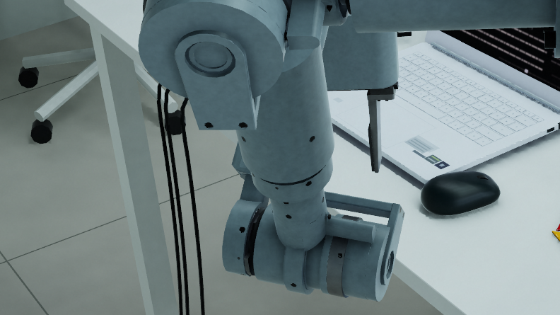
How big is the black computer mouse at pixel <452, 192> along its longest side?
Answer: 0.3 ft
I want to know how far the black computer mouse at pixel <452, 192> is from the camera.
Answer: 5.1 ft
